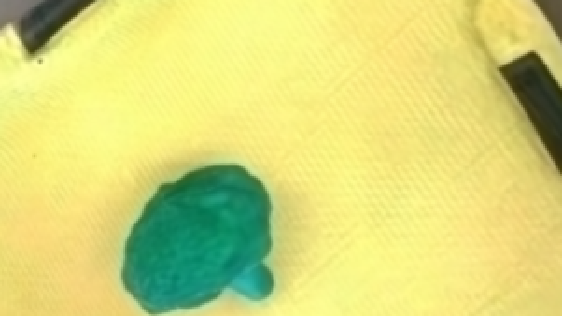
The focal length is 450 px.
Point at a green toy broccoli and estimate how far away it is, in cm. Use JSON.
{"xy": [195, 221], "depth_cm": 13.0}
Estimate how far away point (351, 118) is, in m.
0.180
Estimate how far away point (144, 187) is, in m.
0.176
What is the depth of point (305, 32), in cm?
18.4
